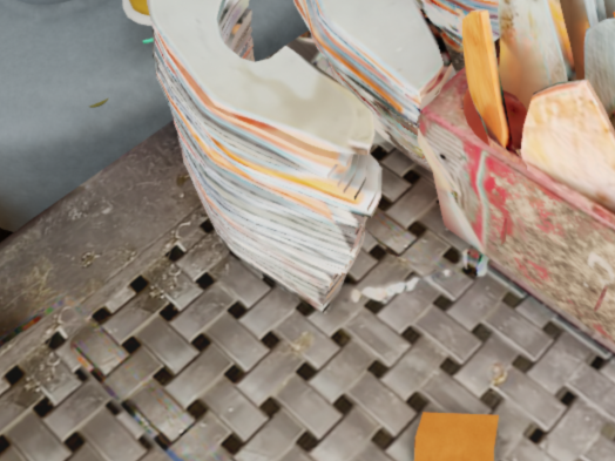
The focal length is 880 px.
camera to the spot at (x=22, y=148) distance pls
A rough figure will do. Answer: 0.86 m
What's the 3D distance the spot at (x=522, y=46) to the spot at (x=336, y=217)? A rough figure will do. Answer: 0.15 m
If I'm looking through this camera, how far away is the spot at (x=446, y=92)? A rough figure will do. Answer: 0.53 m
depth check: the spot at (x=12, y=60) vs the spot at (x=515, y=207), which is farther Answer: The spot at (x=12, y=60)
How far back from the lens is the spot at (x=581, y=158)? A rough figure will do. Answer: 0.47 m
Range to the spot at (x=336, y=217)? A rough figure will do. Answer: 0.51 m
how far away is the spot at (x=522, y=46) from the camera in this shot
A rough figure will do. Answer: 0.51 m
